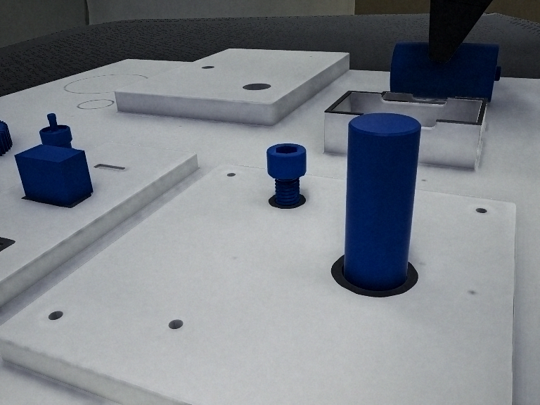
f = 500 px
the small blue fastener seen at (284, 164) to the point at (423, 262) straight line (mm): 52
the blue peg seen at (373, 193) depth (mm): 114
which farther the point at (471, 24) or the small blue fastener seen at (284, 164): point at (471, 24)
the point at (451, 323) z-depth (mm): 113
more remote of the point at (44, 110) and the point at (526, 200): point at (44, 110)
